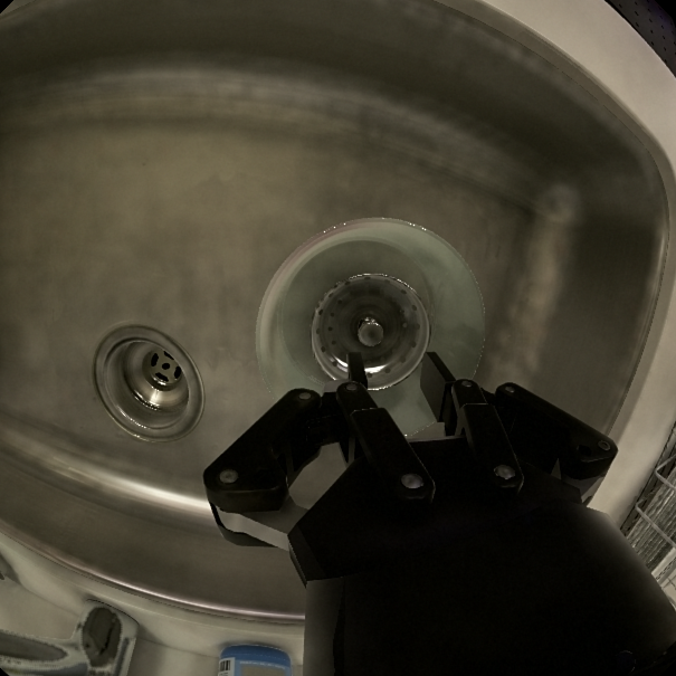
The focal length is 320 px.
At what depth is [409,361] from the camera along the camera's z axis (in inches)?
8.88

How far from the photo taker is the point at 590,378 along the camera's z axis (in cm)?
20.0

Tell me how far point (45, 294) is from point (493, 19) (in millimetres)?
391

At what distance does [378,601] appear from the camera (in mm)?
36

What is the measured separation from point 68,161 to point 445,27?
0.303 meters

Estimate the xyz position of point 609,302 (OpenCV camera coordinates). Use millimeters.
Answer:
(214, -29, 190)

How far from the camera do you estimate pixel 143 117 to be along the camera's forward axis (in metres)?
0.186

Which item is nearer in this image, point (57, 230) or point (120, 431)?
point (57, 230)

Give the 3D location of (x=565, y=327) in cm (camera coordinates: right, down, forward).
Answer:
(20.1, -0.9, 23.5)

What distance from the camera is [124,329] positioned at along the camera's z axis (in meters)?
0.246

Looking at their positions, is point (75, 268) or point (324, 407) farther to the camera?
point (75, 268)

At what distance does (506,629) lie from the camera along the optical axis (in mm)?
23

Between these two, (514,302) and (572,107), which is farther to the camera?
(514,302)

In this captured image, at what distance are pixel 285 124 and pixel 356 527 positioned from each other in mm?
254

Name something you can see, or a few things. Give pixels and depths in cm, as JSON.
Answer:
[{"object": "steel strainer", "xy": [367, 325], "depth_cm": 20.8}]

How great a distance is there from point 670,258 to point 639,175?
63mm

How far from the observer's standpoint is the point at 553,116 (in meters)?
0.141

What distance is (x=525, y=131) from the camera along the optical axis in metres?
0.175
